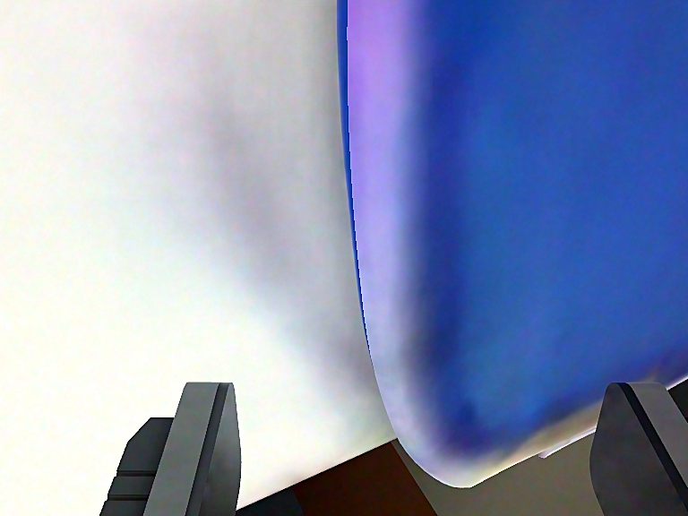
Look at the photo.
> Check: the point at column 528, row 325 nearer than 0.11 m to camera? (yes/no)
no
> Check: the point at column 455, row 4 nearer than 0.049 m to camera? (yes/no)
no
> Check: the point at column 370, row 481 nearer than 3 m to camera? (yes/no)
yes
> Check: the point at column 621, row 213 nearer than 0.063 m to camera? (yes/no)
no
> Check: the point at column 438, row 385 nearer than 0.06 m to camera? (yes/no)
no
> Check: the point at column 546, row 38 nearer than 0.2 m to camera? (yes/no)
yes
